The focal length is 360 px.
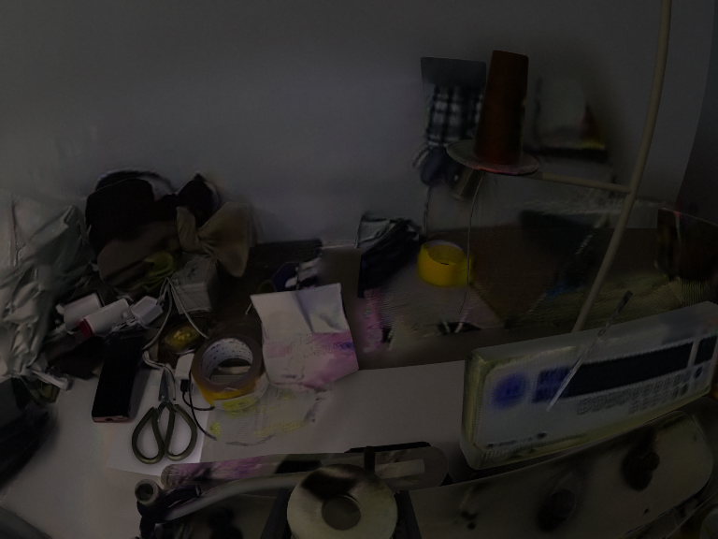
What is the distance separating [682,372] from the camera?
18.4 centimetres

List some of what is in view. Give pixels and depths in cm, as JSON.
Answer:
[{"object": "brown thread cone", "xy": [508, 131], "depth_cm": 33.9}, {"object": "tan cloth", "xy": [226, 245], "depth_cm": 68.3}]

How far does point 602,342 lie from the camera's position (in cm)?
17.6

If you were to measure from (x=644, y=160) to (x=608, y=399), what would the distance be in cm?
32.2

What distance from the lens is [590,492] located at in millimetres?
164

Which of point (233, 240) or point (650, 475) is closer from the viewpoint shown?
point (650, 475)

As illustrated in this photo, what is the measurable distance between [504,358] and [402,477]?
0.10m

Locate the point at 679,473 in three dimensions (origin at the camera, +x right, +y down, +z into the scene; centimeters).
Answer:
(23.8, 15.1, 15.7)

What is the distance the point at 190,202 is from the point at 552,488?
0.75 meters

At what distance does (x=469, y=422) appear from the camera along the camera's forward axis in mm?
187

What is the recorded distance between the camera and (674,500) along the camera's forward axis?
150mm

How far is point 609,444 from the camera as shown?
19.3cm

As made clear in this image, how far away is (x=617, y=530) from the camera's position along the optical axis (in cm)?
14.7

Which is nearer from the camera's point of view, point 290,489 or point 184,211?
point 290,489

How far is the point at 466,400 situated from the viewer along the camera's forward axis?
0.19 metres

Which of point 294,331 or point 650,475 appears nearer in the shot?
point 650,475

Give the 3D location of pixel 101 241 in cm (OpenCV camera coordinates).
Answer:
(-54.3, -5.8, 61.6)

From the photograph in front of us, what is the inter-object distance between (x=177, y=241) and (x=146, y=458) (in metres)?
0.43
